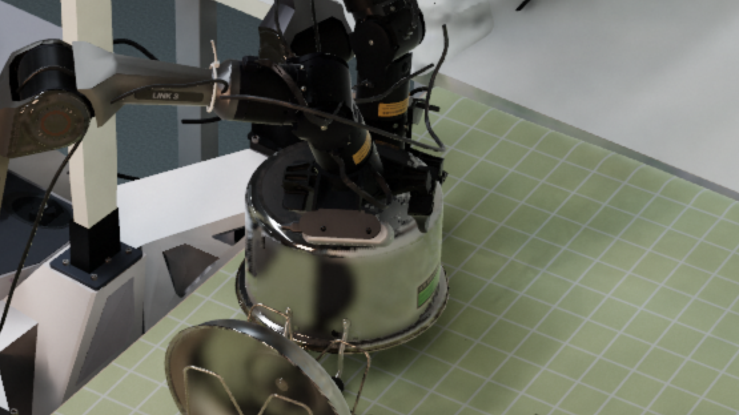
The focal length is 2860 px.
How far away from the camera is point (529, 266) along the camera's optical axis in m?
3.094

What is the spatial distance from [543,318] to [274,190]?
1.059 ft

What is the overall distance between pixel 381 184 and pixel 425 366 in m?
0.301

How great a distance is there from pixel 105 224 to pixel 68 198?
260 mm

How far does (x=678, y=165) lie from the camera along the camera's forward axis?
325.7cm

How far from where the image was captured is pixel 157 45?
4.764 metres

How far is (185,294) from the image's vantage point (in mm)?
3261

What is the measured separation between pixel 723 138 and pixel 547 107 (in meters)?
0.207

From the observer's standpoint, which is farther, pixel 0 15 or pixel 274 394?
pixel 0 15

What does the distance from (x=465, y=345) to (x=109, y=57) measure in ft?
1.898

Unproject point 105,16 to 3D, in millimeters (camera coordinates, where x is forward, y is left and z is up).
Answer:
(2889, 267, 194)

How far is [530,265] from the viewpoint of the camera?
3.096 m

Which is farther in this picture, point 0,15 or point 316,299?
point 0,15

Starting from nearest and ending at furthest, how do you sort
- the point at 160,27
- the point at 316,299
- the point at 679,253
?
the point at 316,299 → the point at 679,253 → the point at 160,27

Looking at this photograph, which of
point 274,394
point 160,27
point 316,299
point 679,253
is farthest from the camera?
point 160,27

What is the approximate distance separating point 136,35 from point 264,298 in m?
1.899

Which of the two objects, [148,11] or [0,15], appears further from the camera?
[148,11]

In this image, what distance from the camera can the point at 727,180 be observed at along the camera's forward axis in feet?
10.618

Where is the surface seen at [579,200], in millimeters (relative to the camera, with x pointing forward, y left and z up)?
(3192, -234, 8)

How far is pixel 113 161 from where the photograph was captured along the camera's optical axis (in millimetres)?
3002

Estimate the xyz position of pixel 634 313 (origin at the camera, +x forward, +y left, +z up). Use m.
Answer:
(3.035, -0.280, -0.112)

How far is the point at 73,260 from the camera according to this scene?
3.049 m

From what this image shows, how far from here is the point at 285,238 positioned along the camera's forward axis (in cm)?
288.1
